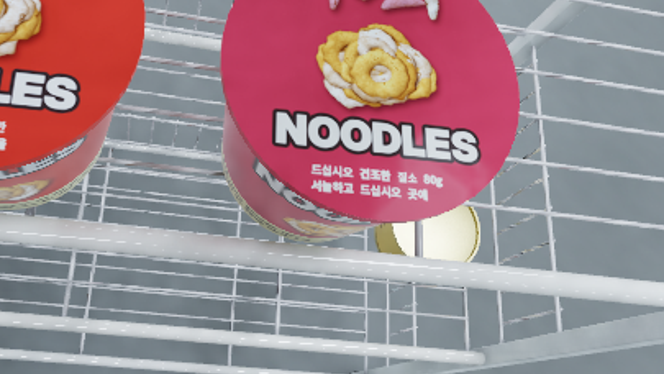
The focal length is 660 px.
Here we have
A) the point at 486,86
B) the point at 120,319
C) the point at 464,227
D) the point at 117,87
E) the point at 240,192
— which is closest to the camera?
the point at 117,87

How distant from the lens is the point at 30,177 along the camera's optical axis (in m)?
0.192

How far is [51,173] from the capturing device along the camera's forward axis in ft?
0.651

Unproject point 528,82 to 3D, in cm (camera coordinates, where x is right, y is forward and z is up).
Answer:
(31.4, 109.7, 16.9)

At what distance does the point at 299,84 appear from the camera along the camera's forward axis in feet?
0.632

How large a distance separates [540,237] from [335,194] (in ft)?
2.896

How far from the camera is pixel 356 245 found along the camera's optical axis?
916 mm

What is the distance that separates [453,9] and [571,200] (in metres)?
0.894

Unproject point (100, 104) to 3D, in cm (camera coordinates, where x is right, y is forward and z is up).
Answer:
(-6.3, 17.3, 2.3)

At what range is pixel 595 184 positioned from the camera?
3.522 ft

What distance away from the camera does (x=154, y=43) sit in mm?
913

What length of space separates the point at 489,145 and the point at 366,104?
0.132ft

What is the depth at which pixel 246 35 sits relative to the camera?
193 mm

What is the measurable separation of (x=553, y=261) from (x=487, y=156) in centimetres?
30.9

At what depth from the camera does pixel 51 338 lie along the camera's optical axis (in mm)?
756

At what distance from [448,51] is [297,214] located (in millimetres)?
71

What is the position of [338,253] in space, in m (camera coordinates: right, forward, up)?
(0.002, 0.258, -0.026)

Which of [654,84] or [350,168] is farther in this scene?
[654,84]

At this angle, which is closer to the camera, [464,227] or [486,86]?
[486,86]

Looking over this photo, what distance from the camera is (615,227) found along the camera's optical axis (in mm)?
1059

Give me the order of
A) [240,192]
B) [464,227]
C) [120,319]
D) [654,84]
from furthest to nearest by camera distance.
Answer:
[654,84] > [120,319] > [464,227] > [240,192]

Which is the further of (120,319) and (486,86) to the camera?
(120,319)
